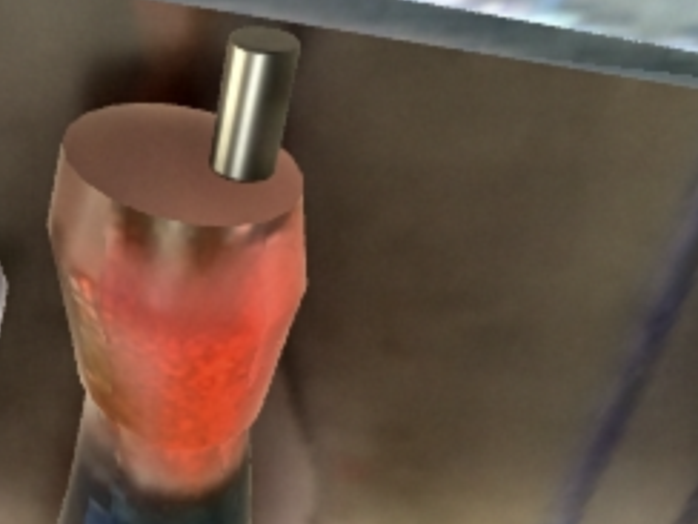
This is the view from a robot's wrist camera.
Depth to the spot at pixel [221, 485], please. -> 10.6 cm, roughly.
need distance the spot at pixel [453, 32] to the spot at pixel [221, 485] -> About 6.0 cm, straight-line.
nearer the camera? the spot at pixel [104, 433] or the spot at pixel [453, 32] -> The spot at pixel [453, 32] is closest.
